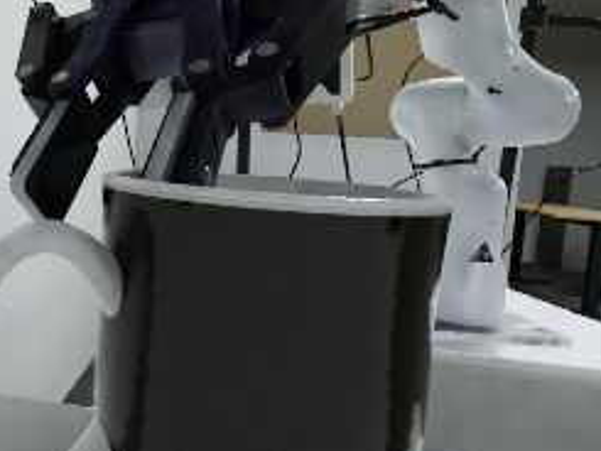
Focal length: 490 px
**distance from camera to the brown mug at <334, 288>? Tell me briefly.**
Seen from the camera, the brown mug at <334, 288> lies at a depth of 101 millimeters.

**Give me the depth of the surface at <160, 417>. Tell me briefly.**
The surface at <160, 417> appears at a camera distance of 103 millimeters.

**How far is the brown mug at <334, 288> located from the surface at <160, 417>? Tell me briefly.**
Between the brown mug at <334, 288> and the surface at <160, 417>, the distance is 45 millimeters.

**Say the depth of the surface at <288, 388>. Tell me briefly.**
The camera sees the surface at <288, 388> at a depth of 101 millimeters.

